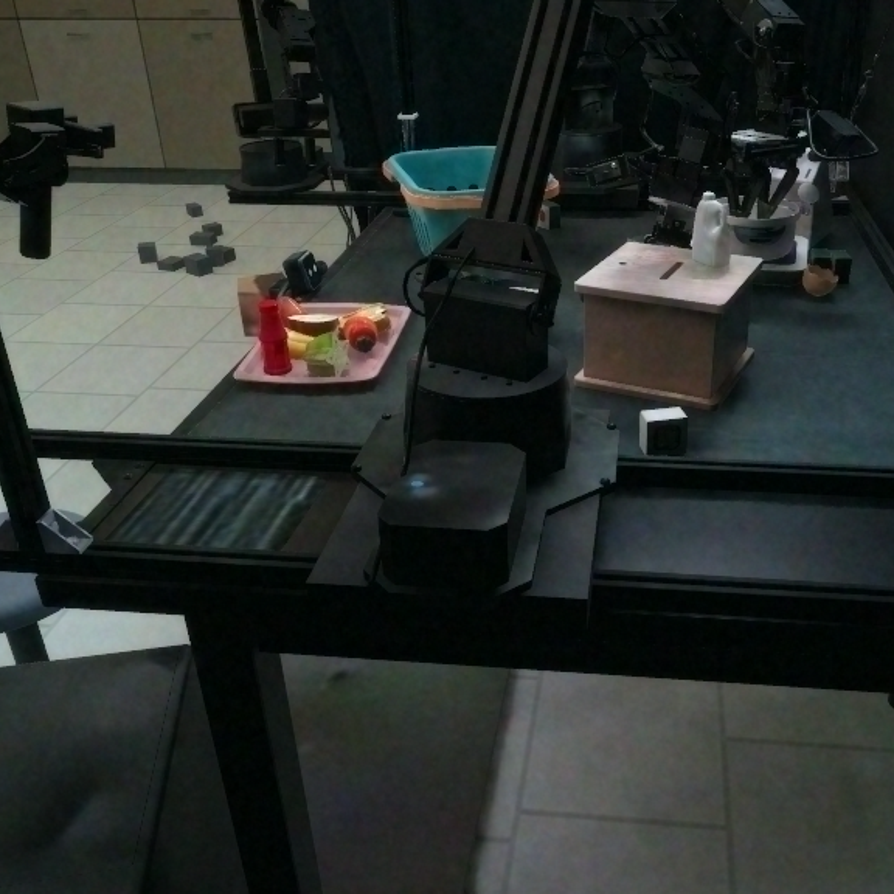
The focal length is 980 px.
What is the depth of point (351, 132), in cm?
177.8
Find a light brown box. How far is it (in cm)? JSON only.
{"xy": [693, 349], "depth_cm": 93.1}
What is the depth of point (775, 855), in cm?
140.1
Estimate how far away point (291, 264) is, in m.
1.212
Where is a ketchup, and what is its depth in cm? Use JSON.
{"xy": [280, 345], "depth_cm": 100.7}
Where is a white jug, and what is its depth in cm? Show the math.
Location: (714, 236)
Edge pixels: (711, 192), (711, 266)
Size in the image = 266 - 192 = 74 px
Real size ~ 7.1 cm
Depth = focal length * real size / size in the image = 980 * 7.1 / 74 = 94.0 cm
